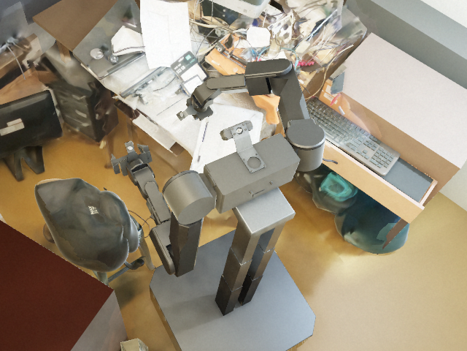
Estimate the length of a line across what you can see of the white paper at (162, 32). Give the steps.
Actual span ≈ 20.7 cm
Opposite edges: (142, 34), (189, 30)
Span in the image = √((189 - 142)² + (34 - 30)²) = 47 px
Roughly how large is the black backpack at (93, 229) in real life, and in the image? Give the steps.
Actual span ≈ 39.5 cm
Opposite edges: (69, 178), (113, 271)
Span in the image = √((113 - 69)² + (271 - 178)²) = 103 px
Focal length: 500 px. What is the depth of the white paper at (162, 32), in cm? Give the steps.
Depth = focal length × actual span / span in the image = 500 × 20.7 / 47 = 220.2 cm
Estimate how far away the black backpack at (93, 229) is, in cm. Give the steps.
Depth = focal length × actual span / span in the image = 500 × 39.5 / 103 = 191.7 cm
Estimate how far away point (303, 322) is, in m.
2.258
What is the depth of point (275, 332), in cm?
222.1
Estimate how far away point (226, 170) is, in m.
1.403
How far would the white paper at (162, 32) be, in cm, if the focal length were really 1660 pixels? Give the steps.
Depth = focal length × actual span / span in the image = 1660 × 20.7 / 47 = 731.1 cm
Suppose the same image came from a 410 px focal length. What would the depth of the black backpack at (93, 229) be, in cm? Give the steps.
Depth = focal length × actual span / span in the image = 410 × 39.5 / 103 = 157.2 cm
